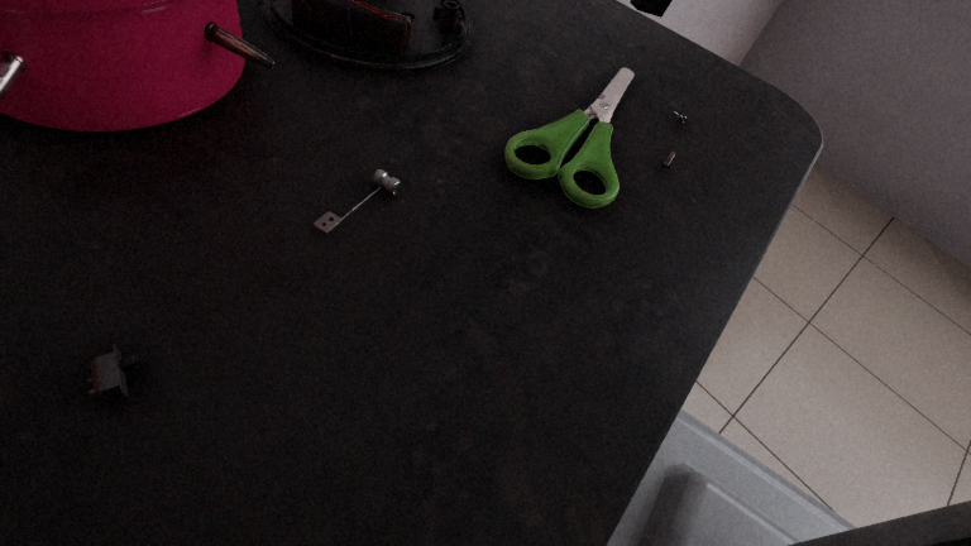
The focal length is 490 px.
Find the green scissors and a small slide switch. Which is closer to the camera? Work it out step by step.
Green scissors: at (598, 157), depth ≈ 23.8 cm
Small slide switch: at (105, 378), depth ≈ 13.4 cm
Depths: 13.4 < 23.8
Answer: small slide switch
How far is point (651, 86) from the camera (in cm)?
30.5
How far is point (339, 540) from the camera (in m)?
0.13
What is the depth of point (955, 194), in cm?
146.1
